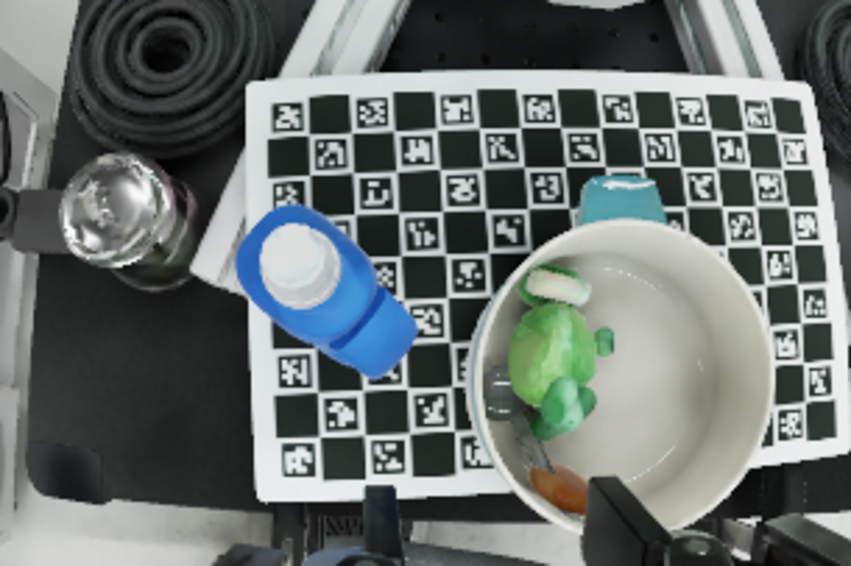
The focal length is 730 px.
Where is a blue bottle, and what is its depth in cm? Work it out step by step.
Position in the image: (369, 324)
Opposite edges: (256, 224), (395, 363)
Size in the image = sqrt((395 - 256)^2 + (363 - 224)^2) = 197 px
Real size ≈ 6.7 cm
Depth = focal length * real size / size in the image = 730 * 6.7 / 197 = 24.8 cm
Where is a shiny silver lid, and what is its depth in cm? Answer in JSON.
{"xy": [99, 216], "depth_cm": 32.0}
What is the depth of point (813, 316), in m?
0.326
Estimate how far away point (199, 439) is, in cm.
38.3
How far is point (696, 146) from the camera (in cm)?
33.4
